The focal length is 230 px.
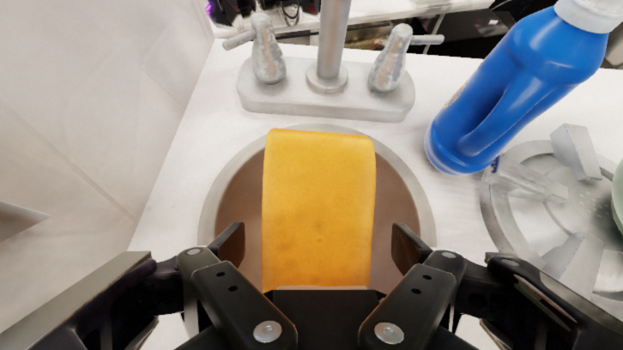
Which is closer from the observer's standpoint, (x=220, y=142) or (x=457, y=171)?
(x=457, y=171)

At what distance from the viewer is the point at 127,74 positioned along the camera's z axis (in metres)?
0.142

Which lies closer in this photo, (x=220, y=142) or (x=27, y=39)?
(x=27, y=39)

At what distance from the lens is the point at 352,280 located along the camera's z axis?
0.374ft

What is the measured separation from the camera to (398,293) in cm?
6.1

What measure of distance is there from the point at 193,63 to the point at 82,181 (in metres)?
0.141

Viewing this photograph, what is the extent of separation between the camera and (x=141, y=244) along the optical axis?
0.156 metres

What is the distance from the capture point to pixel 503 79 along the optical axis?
121mm

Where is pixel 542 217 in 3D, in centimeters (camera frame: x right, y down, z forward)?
(15.8, 2.9, 15.8)

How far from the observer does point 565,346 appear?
60mm

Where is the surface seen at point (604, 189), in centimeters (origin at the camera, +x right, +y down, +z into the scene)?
(20.8, 1.0, 16.5)

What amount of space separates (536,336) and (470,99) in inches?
4.91

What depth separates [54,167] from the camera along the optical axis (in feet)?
0.350

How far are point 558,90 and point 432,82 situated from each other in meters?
0.131

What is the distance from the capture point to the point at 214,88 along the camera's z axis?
0.720ft

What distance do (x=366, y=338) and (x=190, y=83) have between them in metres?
0.233

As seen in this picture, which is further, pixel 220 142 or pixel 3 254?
pixel 220 142

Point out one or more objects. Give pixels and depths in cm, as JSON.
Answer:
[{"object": "blue bottle", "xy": [503, 110], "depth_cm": 11.8}, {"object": "orange block", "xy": [315, 233], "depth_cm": 11.5}, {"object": "tap spout", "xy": [333, 42], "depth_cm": 16.6}, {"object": "tap knob", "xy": [267, 64], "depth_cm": 18.2}]
